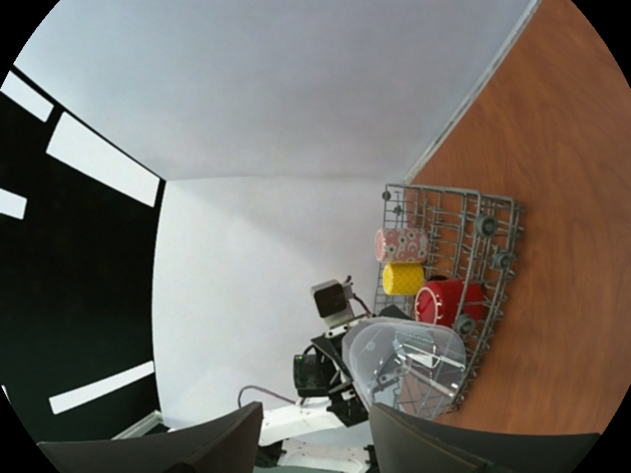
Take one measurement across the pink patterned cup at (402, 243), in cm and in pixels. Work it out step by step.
Real size ≈ 8.2 cm
Endpoints: (402, 228), (402, 262)
Size in pixels = 262 - 228 = 34 px
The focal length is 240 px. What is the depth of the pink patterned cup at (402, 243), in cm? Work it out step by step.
Depth = focal length × real size / size in pixels = 240 × 8.2 / 34 = 57.9 cm
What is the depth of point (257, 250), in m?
0.787
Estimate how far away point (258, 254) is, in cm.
78.5
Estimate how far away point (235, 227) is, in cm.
80.3
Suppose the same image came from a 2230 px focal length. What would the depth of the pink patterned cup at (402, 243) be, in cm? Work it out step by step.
Depth = focal length × real size / size in pixels = 2230 × 8.2 / 34 = 537.8 cm
